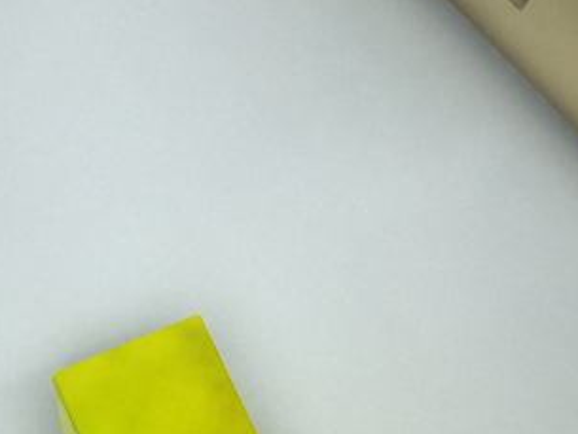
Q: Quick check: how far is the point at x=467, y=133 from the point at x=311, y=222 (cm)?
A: 4 centimeters.
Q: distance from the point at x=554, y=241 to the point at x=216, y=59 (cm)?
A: 8 centimeters.
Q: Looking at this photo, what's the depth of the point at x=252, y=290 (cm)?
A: 75 centimeters.
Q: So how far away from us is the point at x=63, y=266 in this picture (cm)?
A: 76 centimeters.
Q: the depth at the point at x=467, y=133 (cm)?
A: 77 centimeters.
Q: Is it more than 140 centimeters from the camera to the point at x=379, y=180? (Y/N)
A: N.
